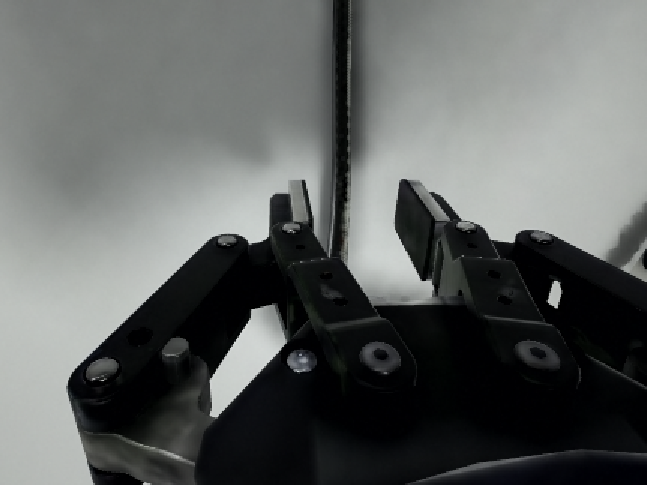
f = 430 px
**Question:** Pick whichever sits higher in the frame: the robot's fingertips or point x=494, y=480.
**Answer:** The robot's fingertips.

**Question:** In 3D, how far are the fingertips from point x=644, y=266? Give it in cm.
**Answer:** 16 centimetres.

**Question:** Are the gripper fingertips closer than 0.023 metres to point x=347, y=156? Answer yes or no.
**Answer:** No.

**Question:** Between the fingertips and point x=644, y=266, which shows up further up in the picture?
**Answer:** The fingertips.

